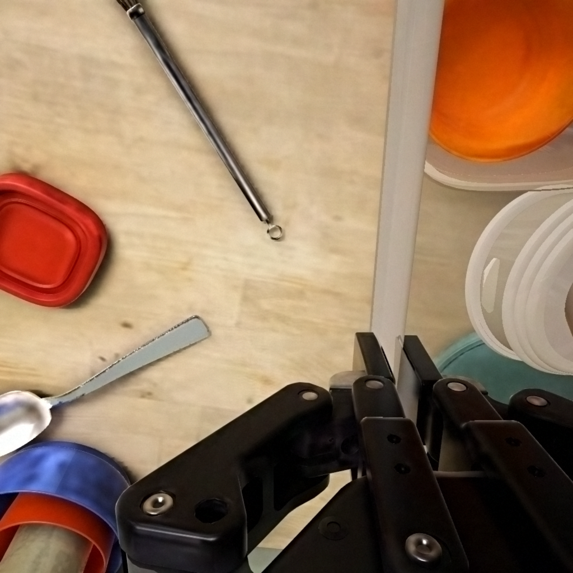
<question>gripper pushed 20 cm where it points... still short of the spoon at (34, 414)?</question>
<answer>No.</answer>
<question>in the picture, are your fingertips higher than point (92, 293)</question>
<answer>No.</answer>
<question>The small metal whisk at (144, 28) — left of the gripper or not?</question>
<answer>Yes.</answer>
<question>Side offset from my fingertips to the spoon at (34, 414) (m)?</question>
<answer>Left 0.208 m.</answer>
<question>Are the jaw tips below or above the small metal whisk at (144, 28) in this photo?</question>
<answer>Below.</answer>
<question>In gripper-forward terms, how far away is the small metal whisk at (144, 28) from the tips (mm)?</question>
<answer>About 65 mm.</answer>
